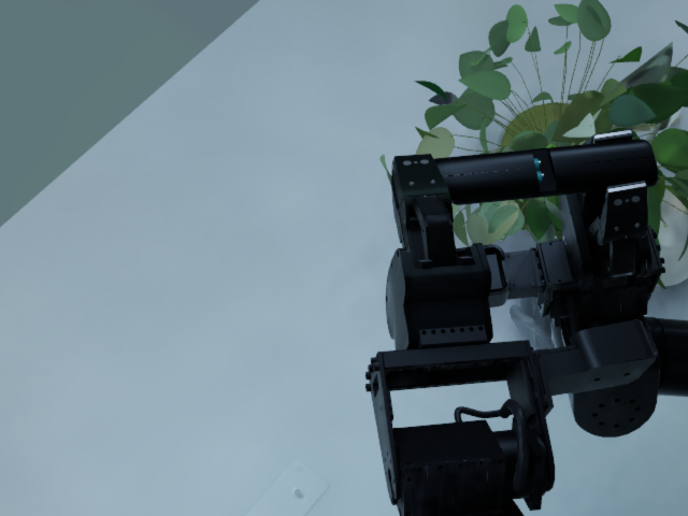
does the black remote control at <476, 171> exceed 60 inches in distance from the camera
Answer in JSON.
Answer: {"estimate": false}
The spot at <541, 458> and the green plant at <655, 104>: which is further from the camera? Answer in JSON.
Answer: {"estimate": "green plant at <655, 104>"}
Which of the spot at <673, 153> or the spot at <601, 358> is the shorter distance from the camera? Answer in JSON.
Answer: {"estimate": "spot at <601, 358>"}
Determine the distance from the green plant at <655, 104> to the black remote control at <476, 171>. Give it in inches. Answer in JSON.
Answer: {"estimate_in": 22.6}
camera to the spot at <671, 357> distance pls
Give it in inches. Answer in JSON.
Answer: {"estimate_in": 35.7}
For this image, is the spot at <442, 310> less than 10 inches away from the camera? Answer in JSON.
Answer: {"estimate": false}
